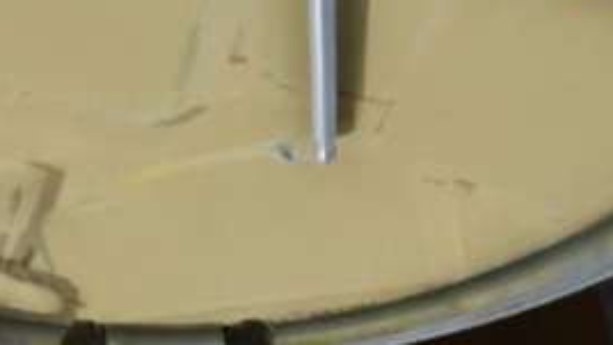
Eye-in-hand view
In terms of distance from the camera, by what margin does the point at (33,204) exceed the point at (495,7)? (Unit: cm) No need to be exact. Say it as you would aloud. four centimetres
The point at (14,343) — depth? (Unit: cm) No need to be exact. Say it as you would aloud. twenty-nine centimetres
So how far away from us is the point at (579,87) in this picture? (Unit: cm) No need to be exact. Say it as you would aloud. twenty-three centimetres
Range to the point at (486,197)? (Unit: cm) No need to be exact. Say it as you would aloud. twenty-five centimetres
